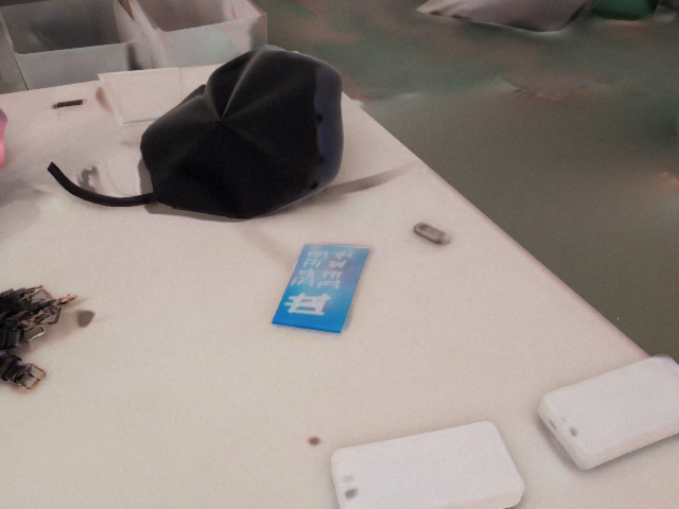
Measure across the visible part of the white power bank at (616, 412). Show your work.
True span ≈ 7.3 cm
Edge pixels: (603, 374), (630, 451)
Span in the image = √((630 - 603)² + (451 - 374)²) = 82 px
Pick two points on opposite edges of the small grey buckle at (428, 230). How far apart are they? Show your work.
True span ≈ 4.9 cm
Edge pixels: (415, 224), (447, 240)
Span in the image = √((447 - 415)² + (240 - 224)²) = 36 px
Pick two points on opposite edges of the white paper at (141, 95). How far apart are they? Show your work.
True span ≈ 12.4 cm
Edge pixels: (110, 98), (180, 92)
Span in the image = √((180 - 110)² + (98 - 92)²) = 70 px
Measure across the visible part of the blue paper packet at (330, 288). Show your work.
True span ≈ 8.1 cm
Edge pixels: (291, 275), (353, 296)
Span in the image = √((353 - 291)² + (296 - 275)²) = 65 px
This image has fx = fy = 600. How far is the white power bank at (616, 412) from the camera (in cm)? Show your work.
Distance = focal length · true span / span in the image = 600 · 7.3 / 82 = 53.4 cm
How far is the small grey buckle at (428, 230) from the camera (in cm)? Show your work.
Distance = focal length · true span / span in the image = 600 · 4.9 / 36 = 81.7 cm
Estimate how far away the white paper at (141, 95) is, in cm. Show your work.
Distance = focal length · true span / span in the image = 600 · 12.4 / 70 = 106.3 cm
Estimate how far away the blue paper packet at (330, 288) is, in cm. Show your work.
Distance = focal length · true span / span in the image = 600 · 8.1 / 65 = 74.8 cm
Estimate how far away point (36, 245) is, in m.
0.773
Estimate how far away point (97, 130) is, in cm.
101.1
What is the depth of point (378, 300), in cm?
69.9
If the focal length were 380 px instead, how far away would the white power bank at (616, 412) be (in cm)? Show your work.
Distance = focal length · true span / span in the image = 380 · 7.3 / 82 = 33.8 cm
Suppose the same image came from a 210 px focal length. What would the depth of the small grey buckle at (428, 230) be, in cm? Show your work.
Distance = focal length · true span / span in the image = 210 · 4.9 / 36 = 28.6 cm
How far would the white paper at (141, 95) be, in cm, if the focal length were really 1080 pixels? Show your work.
Distance = focal length · true span / span in the image = 1080 · 12.4 / 70 = 191.3 cm
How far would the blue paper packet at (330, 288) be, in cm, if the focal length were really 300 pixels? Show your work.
Distance = focal length · true span / span in the image = 300 · 8.1 / 65 = 37.4 cm
